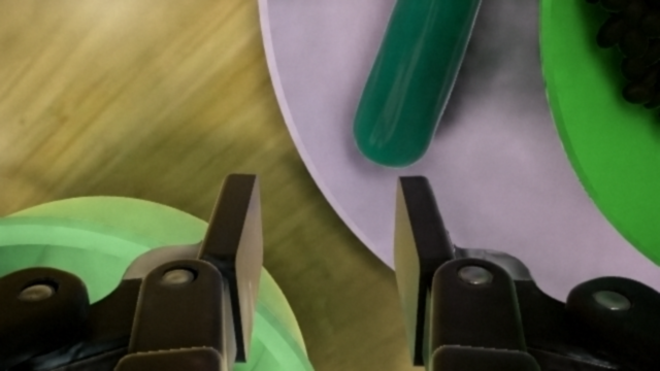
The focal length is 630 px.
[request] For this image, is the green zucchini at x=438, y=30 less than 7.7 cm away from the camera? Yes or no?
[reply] No.
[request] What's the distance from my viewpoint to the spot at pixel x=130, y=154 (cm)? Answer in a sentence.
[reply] I'd say 22.5 cm.
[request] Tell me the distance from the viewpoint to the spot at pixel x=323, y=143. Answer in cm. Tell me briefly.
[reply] Approximately 20.0 cm.
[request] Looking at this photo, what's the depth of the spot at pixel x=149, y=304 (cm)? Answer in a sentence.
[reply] The depth is 8.7 cm.
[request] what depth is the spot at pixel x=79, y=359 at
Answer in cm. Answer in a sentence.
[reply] The spot at pixel x=79, y=359 sits about 8.8 cm away.
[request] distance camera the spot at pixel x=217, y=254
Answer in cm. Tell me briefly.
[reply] About 10.4 cm.
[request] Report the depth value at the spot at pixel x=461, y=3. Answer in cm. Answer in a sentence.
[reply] It's about 16.4 cm away.
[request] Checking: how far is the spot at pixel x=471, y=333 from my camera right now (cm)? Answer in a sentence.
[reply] I'd say 8.2 cm.
